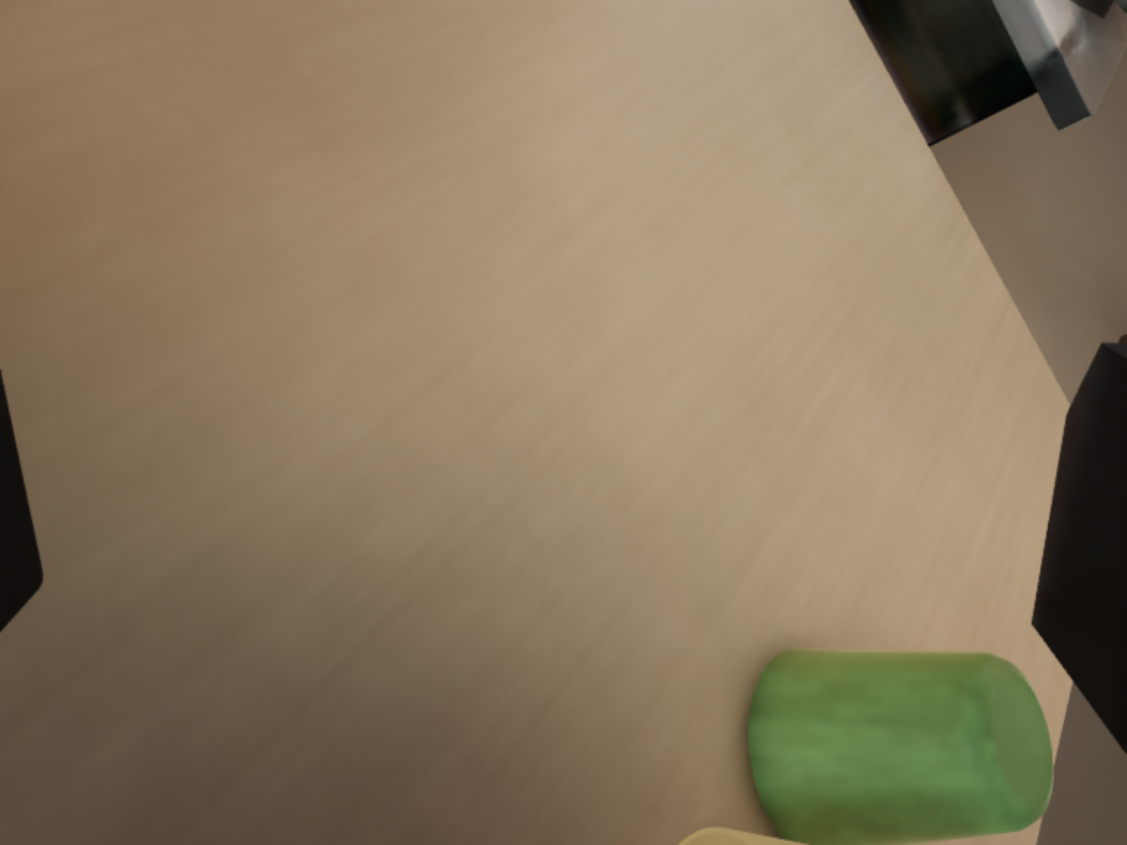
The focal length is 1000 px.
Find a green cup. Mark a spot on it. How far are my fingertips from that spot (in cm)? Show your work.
Where the fingertips would meet: pixel (536, 470), depth ≈ 7.7 cm
Green cup: pixel (901, 763), depth ≈ 32.7 cm
Ahead = object depth − fingertip depth = 32.7 − 7.7 = 25.0 cm
Right of the fingertips ≈ 11.3 cm
Down from the fingertips ≈ 10.8 cm
Total distance = √(ahead² + right² + down²) = √(25.0² + 11.3² + 10.8²) = 29.5 cm
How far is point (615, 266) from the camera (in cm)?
39.0
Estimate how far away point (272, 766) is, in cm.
24.5
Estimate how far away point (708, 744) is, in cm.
35.1
